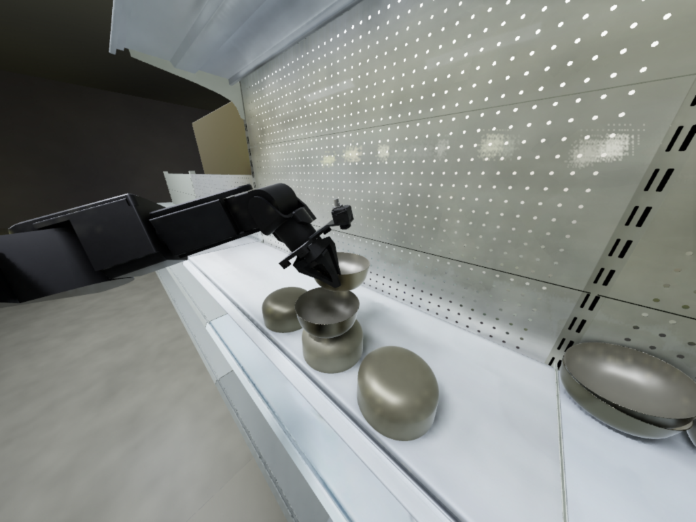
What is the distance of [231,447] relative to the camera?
97.4 centimetres

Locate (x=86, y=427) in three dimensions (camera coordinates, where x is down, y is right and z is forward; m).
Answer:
(0.863, -1.357, 1.047)

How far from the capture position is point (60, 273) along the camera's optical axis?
0.266 meters

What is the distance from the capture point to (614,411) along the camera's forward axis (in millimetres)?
279

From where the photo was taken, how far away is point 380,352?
34.7 cm

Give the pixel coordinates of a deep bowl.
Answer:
(409,395)

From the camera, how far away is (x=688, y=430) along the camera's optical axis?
278 millimetres

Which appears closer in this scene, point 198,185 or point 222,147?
point 222,147

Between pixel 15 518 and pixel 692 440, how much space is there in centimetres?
195.0

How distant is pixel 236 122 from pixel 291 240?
126.4cm

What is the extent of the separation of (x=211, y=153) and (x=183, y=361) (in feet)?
5.059

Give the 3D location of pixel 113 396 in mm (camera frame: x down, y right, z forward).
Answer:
(801, -1383, 1191)

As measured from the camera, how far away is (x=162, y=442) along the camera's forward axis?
39.04 inches

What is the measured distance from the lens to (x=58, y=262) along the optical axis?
267 millimetres

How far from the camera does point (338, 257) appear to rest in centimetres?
48.3

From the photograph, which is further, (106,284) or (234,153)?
(234,153)

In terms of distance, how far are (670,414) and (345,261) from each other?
536mm

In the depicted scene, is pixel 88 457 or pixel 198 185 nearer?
pixel 88 457
